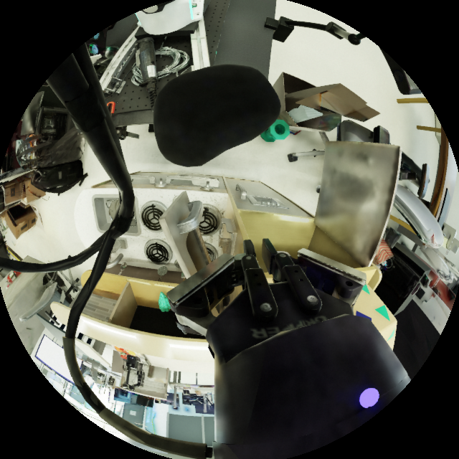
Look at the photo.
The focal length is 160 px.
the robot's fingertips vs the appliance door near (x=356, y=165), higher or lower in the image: Lower
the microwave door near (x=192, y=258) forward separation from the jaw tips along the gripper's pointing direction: 98 mm
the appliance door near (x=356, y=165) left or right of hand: Right
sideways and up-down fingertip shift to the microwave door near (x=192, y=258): Left by 94 mm / down by 70 mm
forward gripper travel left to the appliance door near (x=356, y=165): 130 mm
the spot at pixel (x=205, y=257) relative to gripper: Left by 80 mm / down by 107 mm / forward by 170 mm
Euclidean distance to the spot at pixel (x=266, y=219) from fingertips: 285 mm
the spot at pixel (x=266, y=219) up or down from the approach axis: Down
